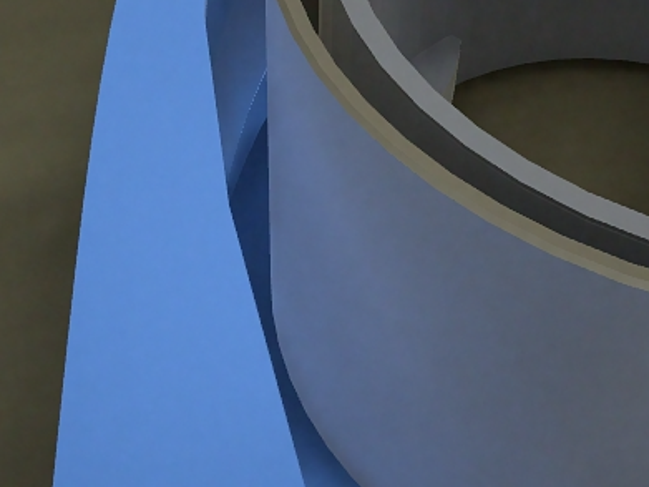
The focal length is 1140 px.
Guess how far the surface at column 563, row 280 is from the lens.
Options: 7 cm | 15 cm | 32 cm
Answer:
7 cm
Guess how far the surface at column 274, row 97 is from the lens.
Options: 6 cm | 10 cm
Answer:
10 cm
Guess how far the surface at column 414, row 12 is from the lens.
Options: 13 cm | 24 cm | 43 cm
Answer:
13 cm
